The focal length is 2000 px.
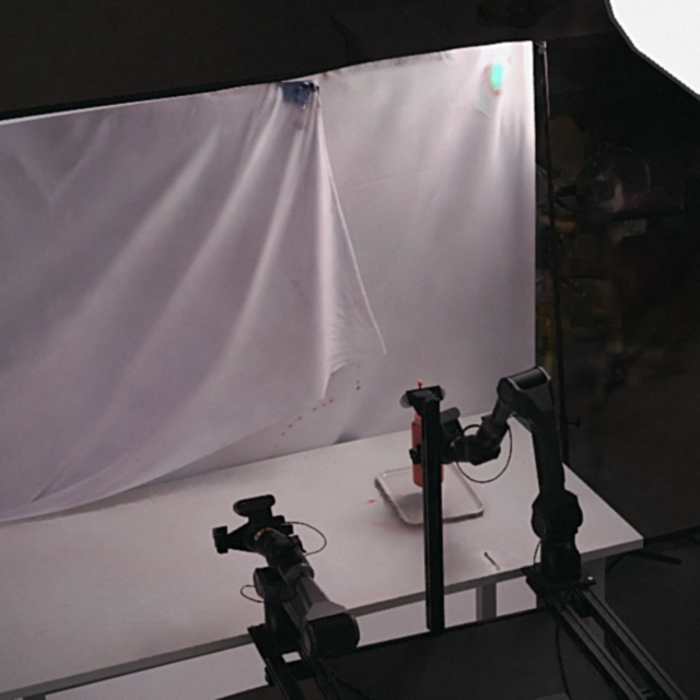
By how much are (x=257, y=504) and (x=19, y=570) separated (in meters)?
0.657

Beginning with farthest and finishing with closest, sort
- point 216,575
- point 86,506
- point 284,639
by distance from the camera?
point 86,506
point 216,575
point 284,639

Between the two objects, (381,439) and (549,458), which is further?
(381,439)

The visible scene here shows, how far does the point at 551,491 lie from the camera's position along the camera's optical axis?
4080 mm

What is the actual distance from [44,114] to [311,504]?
41.69 inches

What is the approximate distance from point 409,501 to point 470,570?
0.322 meters

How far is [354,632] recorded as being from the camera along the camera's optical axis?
3688 mm

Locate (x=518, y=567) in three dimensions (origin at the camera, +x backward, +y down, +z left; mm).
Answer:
(-4248, 461, -359)

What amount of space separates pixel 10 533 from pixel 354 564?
2.595ft

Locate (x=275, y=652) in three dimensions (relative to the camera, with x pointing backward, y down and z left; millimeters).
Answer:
(-3945, 596, 148)

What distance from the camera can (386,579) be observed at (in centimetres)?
422.5

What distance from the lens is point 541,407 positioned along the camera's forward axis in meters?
4.040

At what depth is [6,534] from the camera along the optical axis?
14.632 ft

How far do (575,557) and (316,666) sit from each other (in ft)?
1.954

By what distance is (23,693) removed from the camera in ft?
12.859

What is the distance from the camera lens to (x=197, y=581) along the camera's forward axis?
13.932 ft

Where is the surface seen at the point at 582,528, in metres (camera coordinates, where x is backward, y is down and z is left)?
(-4.383, 0.392, -0.509)

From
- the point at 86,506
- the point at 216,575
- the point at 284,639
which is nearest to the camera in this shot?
the point at 284,639

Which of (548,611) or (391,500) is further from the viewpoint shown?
(391,500)

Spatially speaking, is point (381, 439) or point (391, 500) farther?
point (381, 439)

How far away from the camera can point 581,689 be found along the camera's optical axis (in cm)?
384.6

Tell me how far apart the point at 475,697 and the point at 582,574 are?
1.488ft

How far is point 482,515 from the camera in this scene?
4.453 metres
